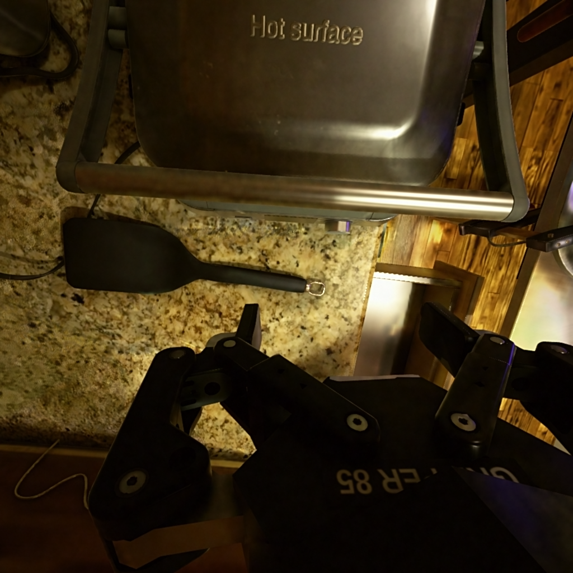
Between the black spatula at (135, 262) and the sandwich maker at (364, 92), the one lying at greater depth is the black spatula.
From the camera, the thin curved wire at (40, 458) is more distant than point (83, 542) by 0.087 m.
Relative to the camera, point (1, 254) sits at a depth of 0.406 m.
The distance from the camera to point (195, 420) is 0.108 m.
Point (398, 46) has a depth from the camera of 0.224 m.
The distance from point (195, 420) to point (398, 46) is 0.280 m.
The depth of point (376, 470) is 0.066 m.
